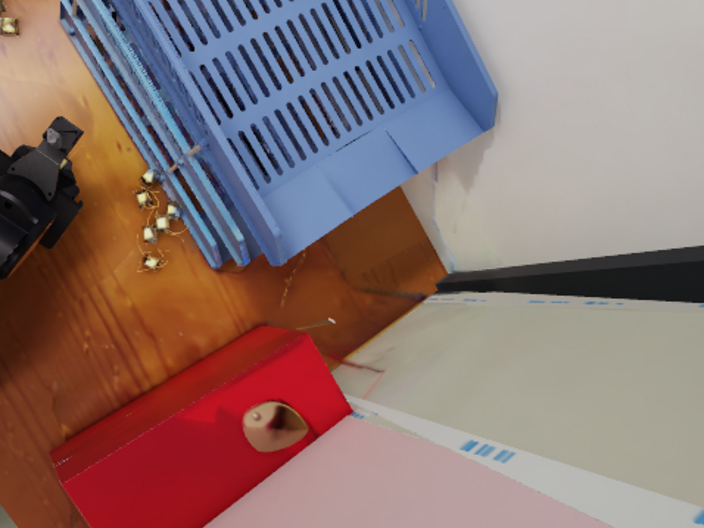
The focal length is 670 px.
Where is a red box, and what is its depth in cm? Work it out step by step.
Pixel: (136, 494)
Edges: (84, 519), (322, 360)
Size in the image = sqrt((322 - 84)^2 + (519 - 360)^2) = 286 px
Physical size ≈ 26.9 cm
Depth = focal length * physical size / size in the image = 670 * 26.9 / 286 = 63.0 cm
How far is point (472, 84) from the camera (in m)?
0.643
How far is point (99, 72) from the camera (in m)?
0.763
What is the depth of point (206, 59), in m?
0.586
